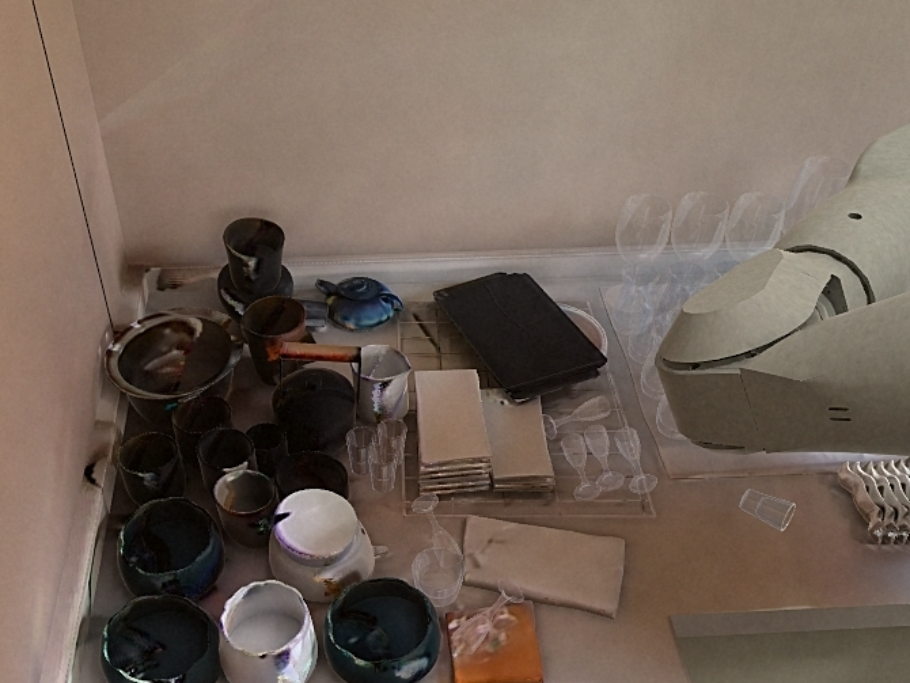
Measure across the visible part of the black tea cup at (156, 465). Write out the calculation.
Actual size ~ 6.5 cm
Opposite edges: (122, 475), (181, 459)
Size in the image = sqrt((181 - 122)**2 + (475 - 459)**2) = 61 px
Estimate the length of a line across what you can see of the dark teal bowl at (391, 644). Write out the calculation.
Actual size ~ 11.3 cm
Opposite edges: (323, 634), (441, 634)
Size in the image = 441 - 323 = 118 px
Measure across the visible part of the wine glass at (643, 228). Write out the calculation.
Actual size ~ 6.6 cm
Opposite edges: (618, 223), (669, 234)
Size in the image = sqrt((669 - 618)**2 + (234 - 223)**2) = 52 px
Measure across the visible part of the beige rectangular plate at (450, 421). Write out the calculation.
Actual size ~ 7.5 cm
Opposite edges: (417, 418), (482, 412)
Size in the image = sqrt((482 - 417)**2 + (418 - 412)**2) = 65 px
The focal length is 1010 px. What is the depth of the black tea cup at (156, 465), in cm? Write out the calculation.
Distance from the camera = focal length * actual size / size in the image = 1010 * 6.5 / 61 = 107.6 cm
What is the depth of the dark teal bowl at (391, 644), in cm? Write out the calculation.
Distance from the camera = focal length * actual size / size in the image = 1010 * 11.3 / 118 = 96.7 cm
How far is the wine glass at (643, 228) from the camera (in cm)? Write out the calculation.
Distance from the camera = focal length * actual size / size in the image = 1010 * 6.6 / 52 = 128.2 cm
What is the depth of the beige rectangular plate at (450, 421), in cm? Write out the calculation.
Distance from the camera = focal length * actual size / size in the image = 1010 * 7.5 / 65 = 116.5 cm
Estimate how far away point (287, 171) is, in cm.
131.5
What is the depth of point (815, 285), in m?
0.702
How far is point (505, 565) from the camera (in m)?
1.057
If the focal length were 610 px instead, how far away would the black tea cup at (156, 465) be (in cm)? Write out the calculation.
Distance from the camera = focal length * actual size / size in the image = 610 * 6.5 / 61 = 65.0 cm
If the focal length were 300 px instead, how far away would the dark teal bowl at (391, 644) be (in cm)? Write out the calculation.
Distance from the camera = focal length * actual size / size in the image = 300 * 11.3 / 118 = 28.7 cm
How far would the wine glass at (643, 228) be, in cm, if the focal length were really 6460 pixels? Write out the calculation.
Distance from the camera = focal length * actual size / size in the image = 6460 * 6.6 / 52 = 819.9 cm
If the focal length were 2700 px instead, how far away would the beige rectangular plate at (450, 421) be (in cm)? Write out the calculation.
Distance from the camera = focal length * actual size / size in the image = 2700 * 7.5 / 65 = 311.5 cm
